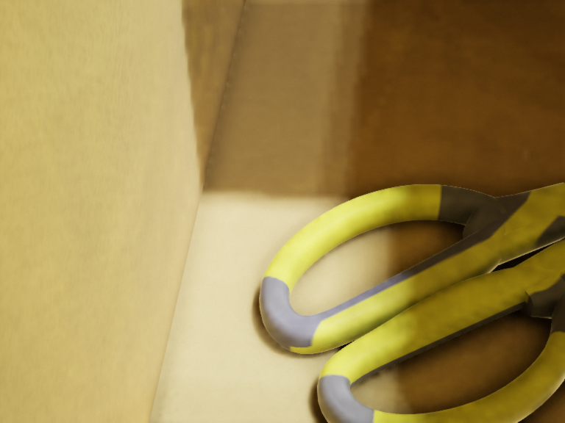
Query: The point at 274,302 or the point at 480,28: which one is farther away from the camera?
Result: point at 480,28
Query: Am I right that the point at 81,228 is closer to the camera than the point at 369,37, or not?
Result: yes
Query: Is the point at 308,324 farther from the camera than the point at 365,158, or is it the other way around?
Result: point at 365,158
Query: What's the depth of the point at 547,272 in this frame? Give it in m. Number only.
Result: 0.326
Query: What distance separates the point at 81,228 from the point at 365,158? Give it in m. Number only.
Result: 0.171
